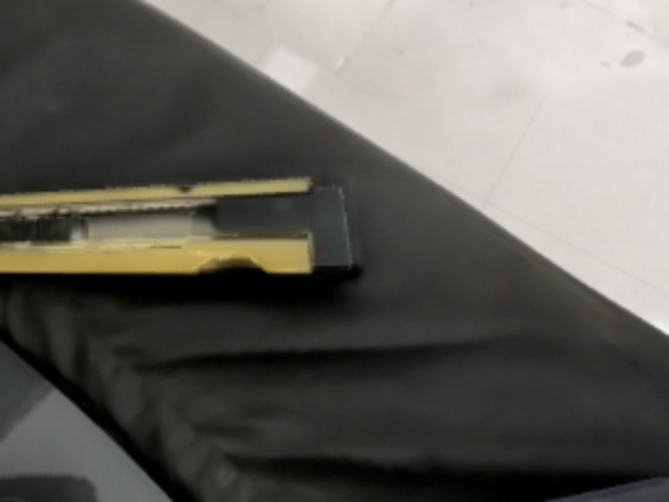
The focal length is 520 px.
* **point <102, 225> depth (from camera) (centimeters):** 10.4
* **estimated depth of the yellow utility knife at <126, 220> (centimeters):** 10.5
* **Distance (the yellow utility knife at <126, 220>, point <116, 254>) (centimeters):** 0.8
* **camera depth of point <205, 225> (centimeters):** 10.5
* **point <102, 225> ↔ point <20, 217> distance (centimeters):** 1.7
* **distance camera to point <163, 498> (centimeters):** 10.4
